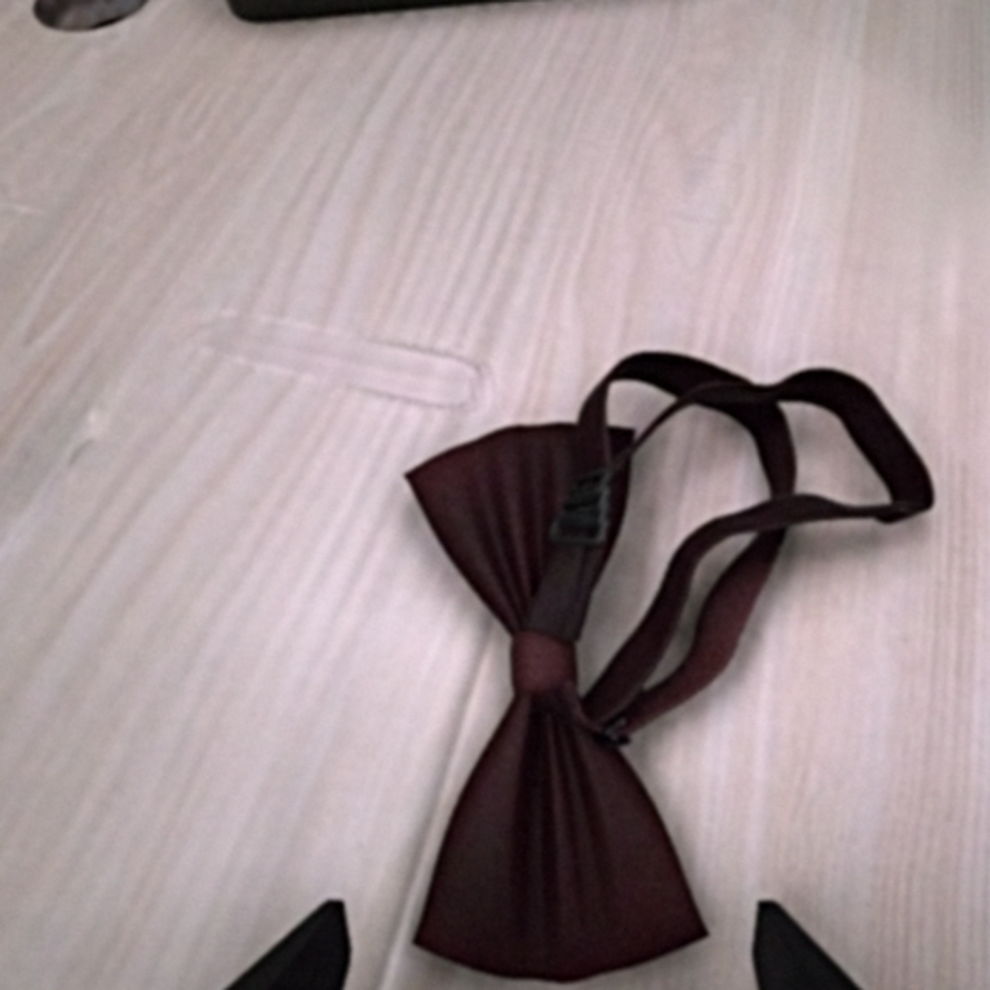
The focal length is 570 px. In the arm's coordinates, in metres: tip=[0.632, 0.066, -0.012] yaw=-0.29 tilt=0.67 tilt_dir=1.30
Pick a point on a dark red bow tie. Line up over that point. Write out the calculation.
Dark red bow tie: at (529, 529)
Spot straight below the gripper: (554, 912)
Offset right in the picture ~ -0.007 m
Offset up in the picture ~ 0.079 m
Picture right, in the arm's axes = (cos(yaw), sin(yaw)) = (cos(-0.29), sin(-0.29)) = (0.958, -0.286)
Picture up, in the arm's axes = (-sin(yaw), cos(yaw)) = (0.286, 0.958)
Move = offset right * picture right + offset up * picture up = -0.007 * (0.958, -0.286) + 0.079 * (0.286, 0.958) = (0.016, 0.078) m
Goal = tip + move = (0.632, 0.066) + (0.016, 0.078) = (0.648, 0.144) m
Length of the move = sqrt(0.016**2 + 0.078**2) = 0.080 m
Already lined up (within 0.02 m)? 0.080 >= 0.02, so no
